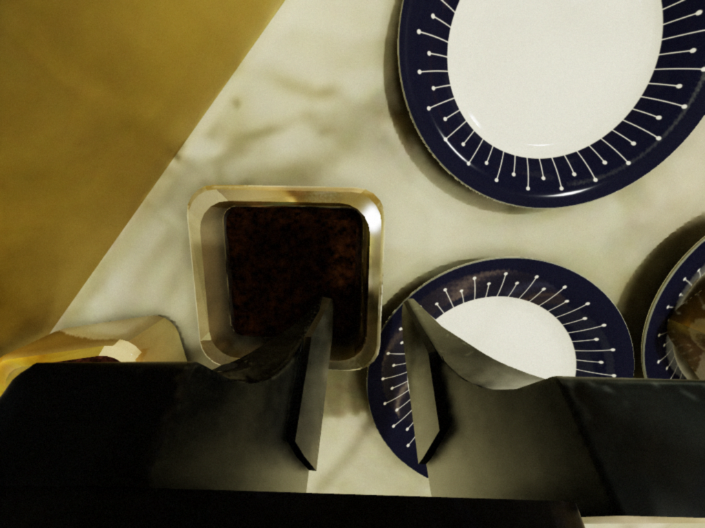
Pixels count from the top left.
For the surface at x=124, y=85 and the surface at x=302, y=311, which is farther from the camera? the surface at x=302, y=311
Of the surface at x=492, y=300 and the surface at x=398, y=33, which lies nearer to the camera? the surface at x=398, y=33
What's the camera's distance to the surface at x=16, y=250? 130 millimetres
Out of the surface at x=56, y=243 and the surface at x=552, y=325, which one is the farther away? the surface at x=552, y=325
